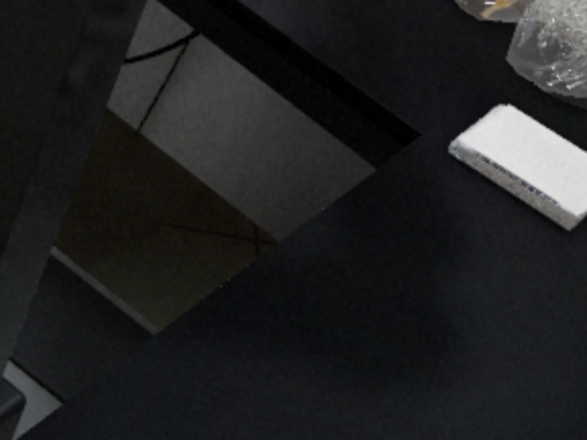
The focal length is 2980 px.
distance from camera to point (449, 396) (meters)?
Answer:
2.6 m
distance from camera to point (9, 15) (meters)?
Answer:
2.5 m
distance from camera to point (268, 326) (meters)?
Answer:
2.6 m
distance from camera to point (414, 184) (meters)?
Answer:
2.8 m
